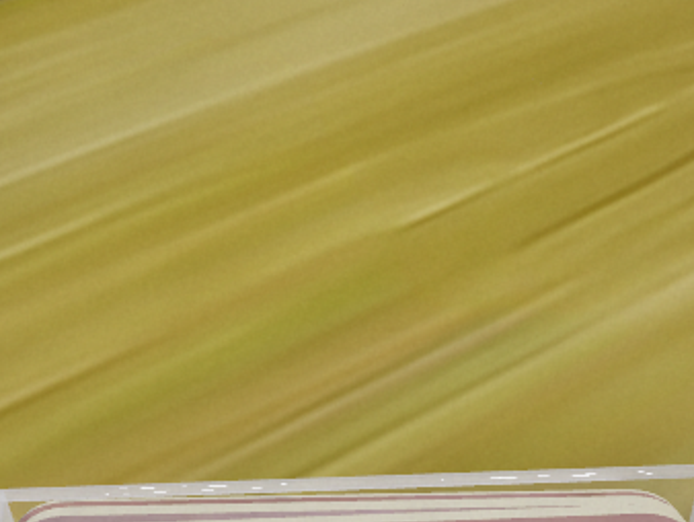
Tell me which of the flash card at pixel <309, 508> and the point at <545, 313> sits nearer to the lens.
The flash card at pixel <309, 508>
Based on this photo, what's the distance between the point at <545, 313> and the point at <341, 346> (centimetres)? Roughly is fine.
~6cm
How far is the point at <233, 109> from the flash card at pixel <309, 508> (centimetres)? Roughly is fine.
~22cm
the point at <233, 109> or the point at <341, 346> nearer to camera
The point at <341, 346>
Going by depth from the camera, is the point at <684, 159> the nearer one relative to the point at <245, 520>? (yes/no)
No
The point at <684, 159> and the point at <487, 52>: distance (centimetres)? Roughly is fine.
~8cm
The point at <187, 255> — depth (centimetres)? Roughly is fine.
~27cm
